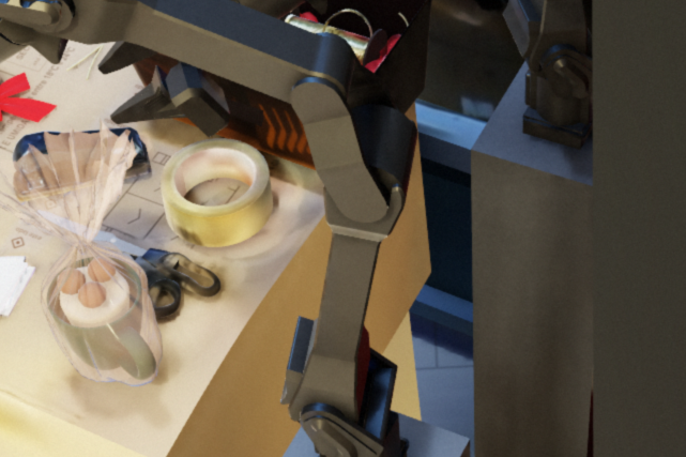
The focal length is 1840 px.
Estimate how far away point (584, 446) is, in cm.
208.9
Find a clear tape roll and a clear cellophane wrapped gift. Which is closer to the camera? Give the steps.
Clear tape roll: pixel (256, 201), depth ≈ 173.5 cm
Clear cellophane wrapped gift: pixel (70, 187), depth ≈ 153.4 cm
Comparison: 153.4 < 173.5
Answer: clear cellophane wrapped gift
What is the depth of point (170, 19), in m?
1.187
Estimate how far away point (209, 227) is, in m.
1.734
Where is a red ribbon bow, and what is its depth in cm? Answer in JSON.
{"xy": [20, 84], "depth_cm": 192.4}
